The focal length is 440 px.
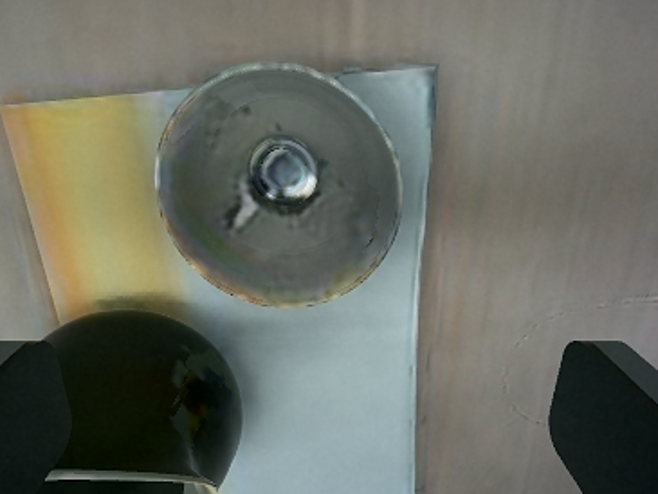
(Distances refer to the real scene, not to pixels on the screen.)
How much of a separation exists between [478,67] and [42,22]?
0.15m

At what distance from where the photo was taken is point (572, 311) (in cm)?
18.7

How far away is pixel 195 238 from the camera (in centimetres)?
14.1

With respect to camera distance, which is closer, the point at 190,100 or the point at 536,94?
the point at 190,100

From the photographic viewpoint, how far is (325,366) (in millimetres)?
188

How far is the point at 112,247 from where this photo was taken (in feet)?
0.55

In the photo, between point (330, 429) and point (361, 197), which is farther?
point (330, 429)

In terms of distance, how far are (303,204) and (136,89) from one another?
70mm

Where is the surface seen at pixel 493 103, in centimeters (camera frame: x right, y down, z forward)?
(5.8, -5.0, 15.6)

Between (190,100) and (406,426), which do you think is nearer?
(190,100)

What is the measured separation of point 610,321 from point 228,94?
0.18 metres

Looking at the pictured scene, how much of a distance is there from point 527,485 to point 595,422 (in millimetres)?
192

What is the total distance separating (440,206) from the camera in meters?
0.17

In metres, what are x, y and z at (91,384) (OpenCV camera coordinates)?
(-0.073, 0.042, 0.133)

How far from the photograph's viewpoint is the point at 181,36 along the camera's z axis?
0.14 meters

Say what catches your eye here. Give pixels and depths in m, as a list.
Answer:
- small grey bowl (249, 190): 0.153 m

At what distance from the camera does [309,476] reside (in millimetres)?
211

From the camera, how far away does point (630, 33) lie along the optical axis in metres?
0.15
